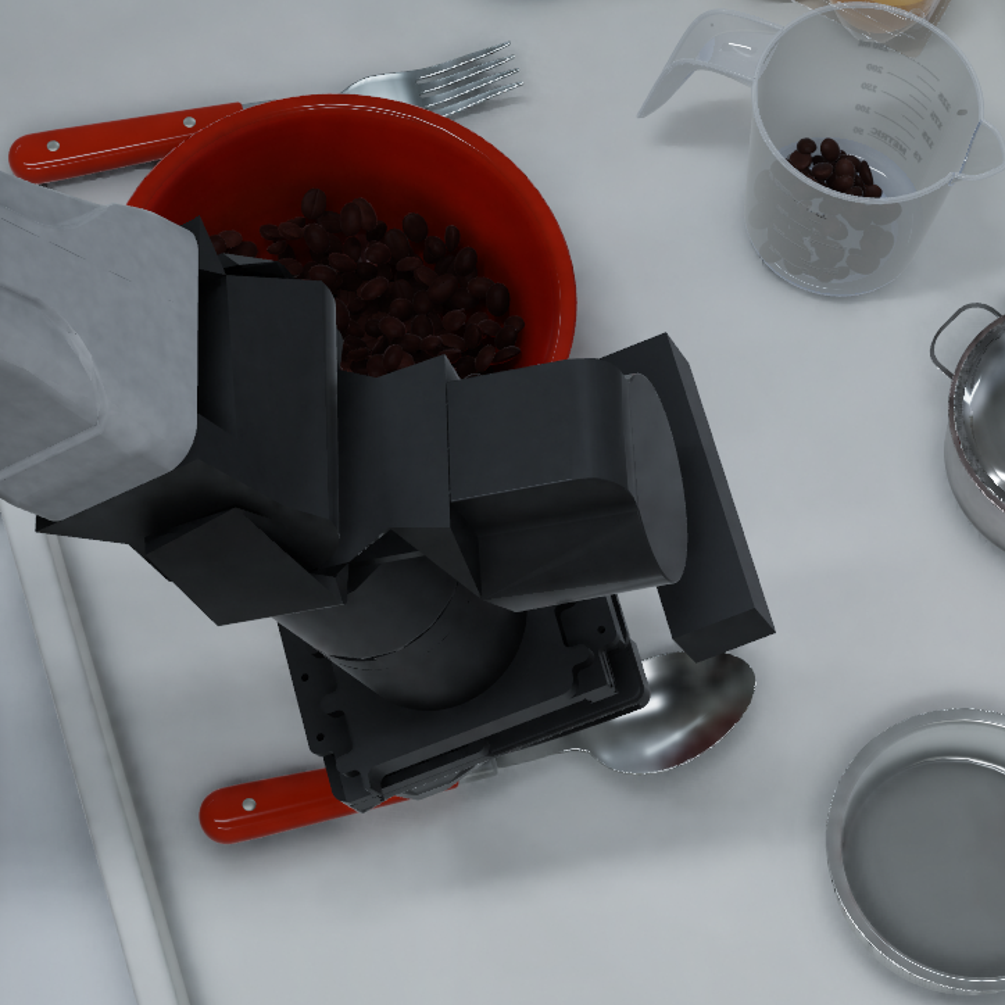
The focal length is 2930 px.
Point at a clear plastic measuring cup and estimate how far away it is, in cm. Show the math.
Location: (898, 127)
Endpoints: (715, 8), (931, 224)
Size in pixels = √((931 - 715)² + (224 - 8)²) = 305 px
True size ≈ 10.9 cm
Depth = focal length · true size / size in pixels = 2930 · 10.9 / 305 = 104.7 cm
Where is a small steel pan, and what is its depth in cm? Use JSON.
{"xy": [921, 846], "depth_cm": 101.1}
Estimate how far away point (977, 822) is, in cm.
101.7
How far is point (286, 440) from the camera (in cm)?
71.7
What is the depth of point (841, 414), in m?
1.077
